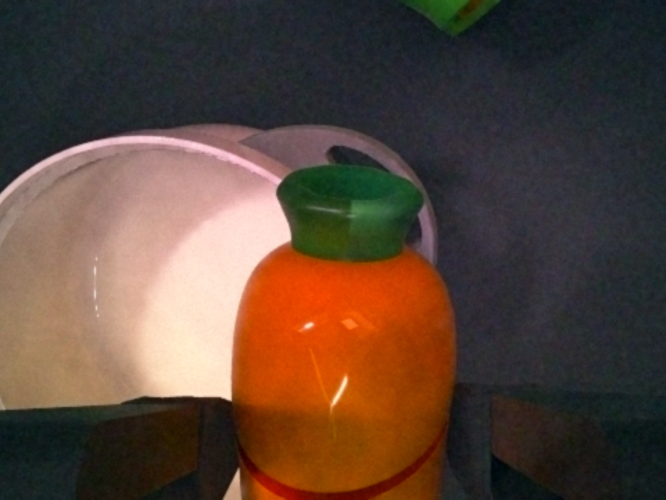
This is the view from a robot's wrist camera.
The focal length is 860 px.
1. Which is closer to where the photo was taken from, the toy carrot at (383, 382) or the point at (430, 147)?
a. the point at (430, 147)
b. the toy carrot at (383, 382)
b.
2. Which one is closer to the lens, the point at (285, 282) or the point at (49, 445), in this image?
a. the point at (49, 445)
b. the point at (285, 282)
a.
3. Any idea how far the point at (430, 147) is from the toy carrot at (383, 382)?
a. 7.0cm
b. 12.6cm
b.
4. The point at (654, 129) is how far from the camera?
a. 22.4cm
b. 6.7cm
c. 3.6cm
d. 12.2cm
a.
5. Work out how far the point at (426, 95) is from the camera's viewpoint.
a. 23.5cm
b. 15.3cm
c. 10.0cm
a.
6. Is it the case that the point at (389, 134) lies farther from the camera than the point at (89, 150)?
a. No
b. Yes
b.
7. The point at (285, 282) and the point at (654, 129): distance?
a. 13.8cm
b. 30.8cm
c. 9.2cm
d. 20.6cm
a.
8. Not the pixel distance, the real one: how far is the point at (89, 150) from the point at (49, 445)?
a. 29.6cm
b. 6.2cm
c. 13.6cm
c.
